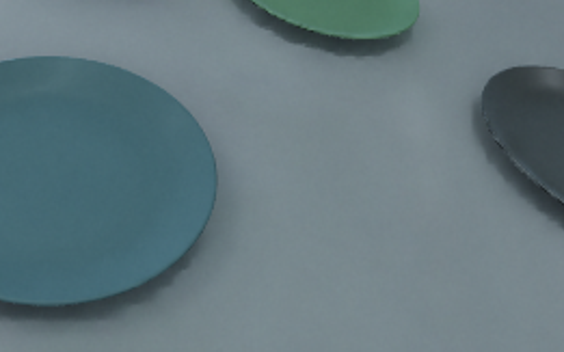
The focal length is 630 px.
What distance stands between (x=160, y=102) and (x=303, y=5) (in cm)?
20.7

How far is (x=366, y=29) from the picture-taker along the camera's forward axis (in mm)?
546

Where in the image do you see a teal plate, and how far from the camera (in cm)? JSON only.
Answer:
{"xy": [24, 221], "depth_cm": 32.2}

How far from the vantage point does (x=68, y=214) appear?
333 mm

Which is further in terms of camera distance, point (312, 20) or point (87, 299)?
point (312, 20)

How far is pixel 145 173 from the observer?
0.368m

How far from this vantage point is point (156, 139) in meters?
0.387

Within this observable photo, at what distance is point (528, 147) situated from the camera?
0.491m

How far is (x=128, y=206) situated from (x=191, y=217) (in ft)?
0.120

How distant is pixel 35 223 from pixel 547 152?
367mm

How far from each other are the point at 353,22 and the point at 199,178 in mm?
254

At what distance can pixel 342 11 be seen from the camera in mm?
559

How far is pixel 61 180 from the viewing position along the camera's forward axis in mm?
347

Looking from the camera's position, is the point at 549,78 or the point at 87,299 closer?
the point at 87,299

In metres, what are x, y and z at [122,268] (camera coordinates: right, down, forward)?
(-0.082, 0.046, 0.316)

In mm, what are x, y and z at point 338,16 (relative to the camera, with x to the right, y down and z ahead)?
(48, -142, 552)

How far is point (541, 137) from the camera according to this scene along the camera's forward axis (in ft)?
1.656
